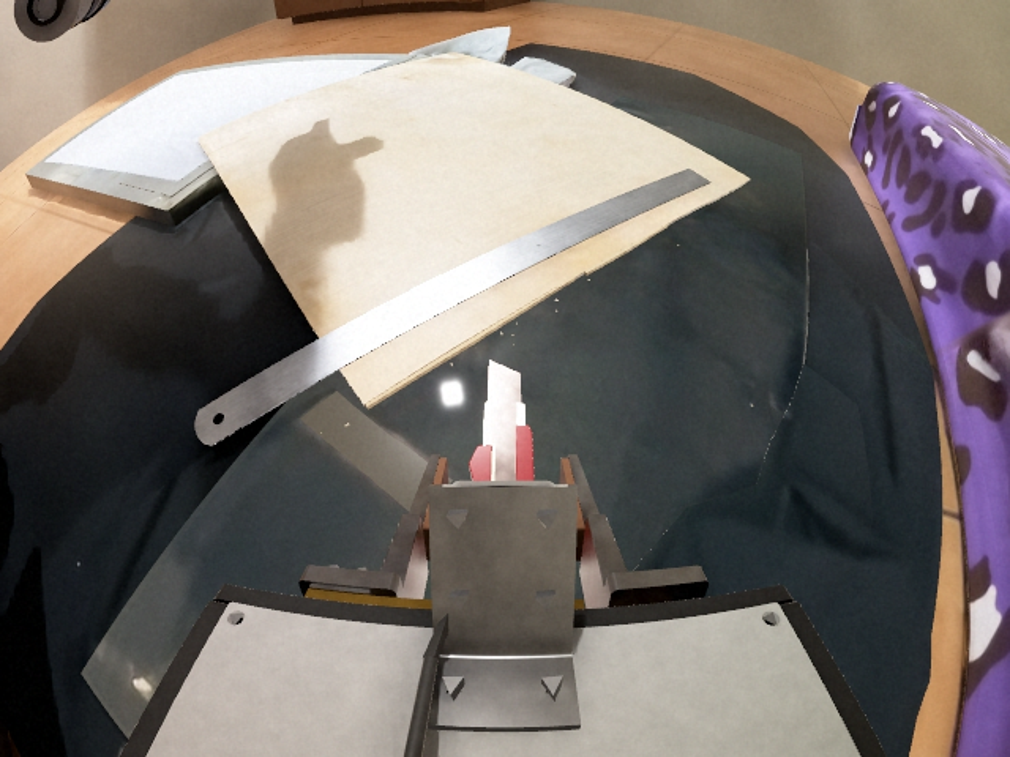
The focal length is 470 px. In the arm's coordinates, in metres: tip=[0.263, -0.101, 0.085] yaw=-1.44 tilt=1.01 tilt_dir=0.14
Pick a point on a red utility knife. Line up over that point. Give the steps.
Red utility knife: pixel (504, 448)
Where the gripper would land: (504, 484)
Gap right in the picture ≈ -0.001 m
Gap up in the picture ≈ 0.018 m
Picture right, in the arm's axes = (cos(yaw), sin(yaw)) = (cos(-1.44), sin(-1.44)) = (0.130, -0.991)
Picture up, in the arm's axes = (-sin(yaw), cos(yaw)) = (0.991, 0.130)
Move = gap right · picture right + gap up · picture up = -0.001 · (0.130, -0.991) + 0.018 · (0.991, 0.130) = (0.018, 0.003) m
Target = tip + move = (0.263, -0.101) + (0.018, 0.003) = (0.281, -0.098) m
Distance to move = √(0.018² + 0.003²) = 0.018 m
Lined up before the move (within 0.02 m)? 0.018 < 0.02, so yes
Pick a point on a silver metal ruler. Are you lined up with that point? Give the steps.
Silver metal ruler: pixel (269, 384)
Where the gripper would land: (504, 484)
Gap right in the picture ≈ -0.128 m
Gap up in the picture ≈ 0.054 m
Picture right, in the arm's axes = (cos(yaw), sin(yaw)) = (cos(-1.44), sin(-1.44)) = (0.130, -0.991)
Picture up, in the arm's axes = (-sin(yaw), cos(yaw)) = (0.991, 0.130)
Move = gap right · picture right + gap up · picture up = -0.128 · (0.130, -0.991) + 0.054 · (0.991, 0.130) = (0.037, 0.134) m
Target = tip + move = (0.263, -0.101) + (0.037, 0.134) = (0.300, 0.033) m
Distance to move = √(0.037² + 0.134²) = 0.139 m
Lined up (within 0.02 m)? 0.139 ≥ 0.02, so no
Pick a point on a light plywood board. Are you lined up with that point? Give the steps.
Light plywood board: pixel (437, 194)
Where the gripper would land: (504, 484)
Gap right in the picture ≈ -0.052 m
Gap up in the picture ≈ 0.232 m
Picture right, in the arm's axes = (cos(yaw), sin(yaw)) = (cos(-1.44), sin(-1.44)) = (0.130, -0.991)
Picture up, in the arm's axes = (-sin(yaw), cos(yaw)) = (0.991, 0.130)
Move = gap right · picture right + gap up · picture up = -0.052 · (0.130, -0.991) + 0.232 · (0.991, 0.130) = (0.223, 0.082) m
Target = tip + move = (0.263, -0.101) + (0.223, 0.082) = (0.486, -0.019) m
Distance to move = √(0.223² + 0.082²) = 0.238 m
Lined up (within 0.02 m)? 0.238 ≥ 0.02, so no
